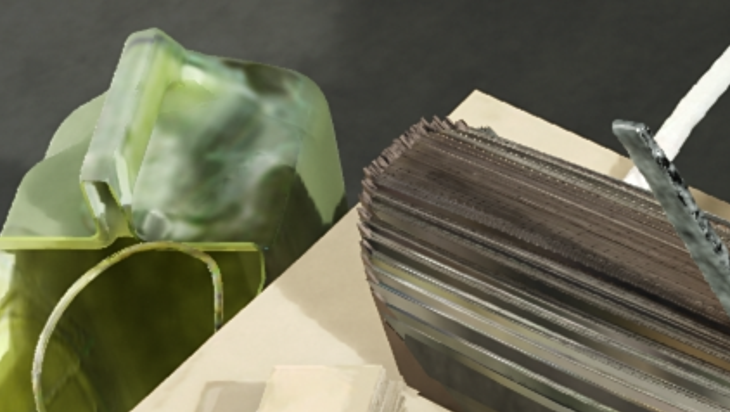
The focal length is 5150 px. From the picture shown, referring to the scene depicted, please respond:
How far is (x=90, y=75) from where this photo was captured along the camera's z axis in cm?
376.3

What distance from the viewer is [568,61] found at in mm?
3639

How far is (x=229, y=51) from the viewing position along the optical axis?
3.743 m

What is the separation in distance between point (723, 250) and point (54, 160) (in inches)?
33.19

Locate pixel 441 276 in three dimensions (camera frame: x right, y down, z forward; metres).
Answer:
(0.038, 0.034, 2.524)

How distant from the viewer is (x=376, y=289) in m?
2.560

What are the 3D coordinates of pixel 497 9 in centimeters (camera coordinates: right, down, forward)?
(9.5, -14.1, 370.1)

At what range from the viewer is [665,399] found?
243.4 cm

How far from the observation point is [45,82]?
3.770 meters

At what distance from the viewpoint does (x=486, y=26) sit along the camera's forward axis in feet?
12.105

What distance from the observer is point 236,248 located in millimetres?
3010

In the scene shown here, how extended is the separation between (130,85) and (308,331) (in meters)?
0.434
